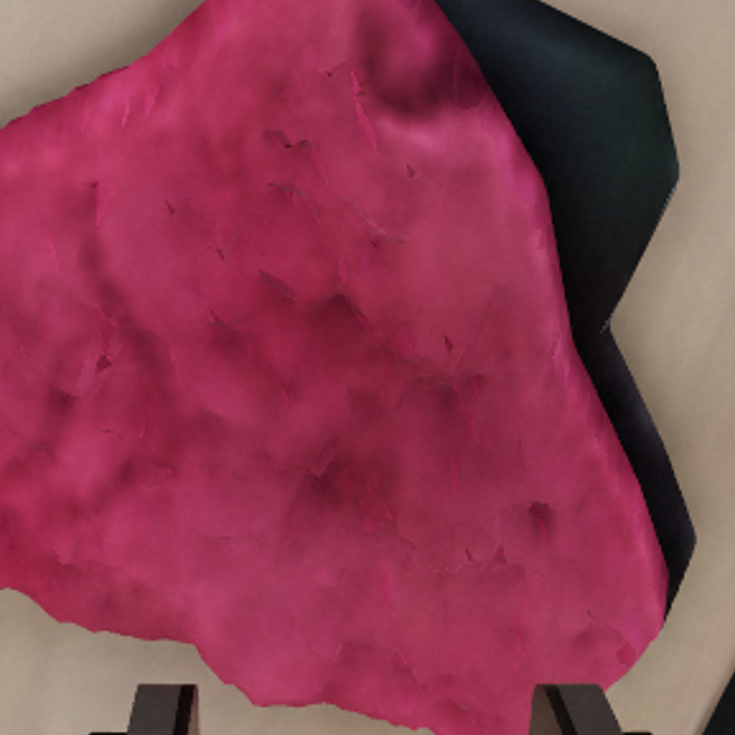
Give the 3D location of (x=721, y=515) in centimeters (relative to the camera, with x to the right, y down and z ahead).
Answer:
(7.8, 3.2, 23.4)

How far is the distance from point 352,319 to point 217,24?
0.057m

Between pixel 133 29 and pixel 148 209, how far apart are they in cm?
3.9

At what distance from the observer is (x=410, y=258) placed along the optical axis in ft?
0.571

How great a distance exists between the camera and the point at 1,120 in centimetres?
18.5

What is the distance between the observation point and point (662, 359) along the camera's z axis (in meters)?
0.218

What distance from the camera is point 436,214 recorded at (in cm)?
17.6

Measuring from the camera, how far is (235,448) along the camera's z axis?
0.186 metres

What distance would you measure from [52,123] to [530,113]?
3.48 inches

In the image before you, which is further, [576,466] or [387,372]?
[576,466]

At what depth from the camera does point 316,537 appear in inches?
7.73

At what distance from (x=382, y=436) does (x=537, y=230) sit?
0.047m

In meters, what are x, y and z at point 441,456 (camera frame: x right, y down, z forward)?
(0.013, 0.016, 0.192)

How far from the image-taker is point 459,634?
0.207 m

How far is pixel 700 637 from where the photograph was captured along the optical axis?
9.75 inches

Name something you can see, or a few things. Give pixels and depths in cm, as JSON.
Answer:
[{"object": "crinkled pink slab", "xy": [141, 324], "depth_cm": 17.5}]
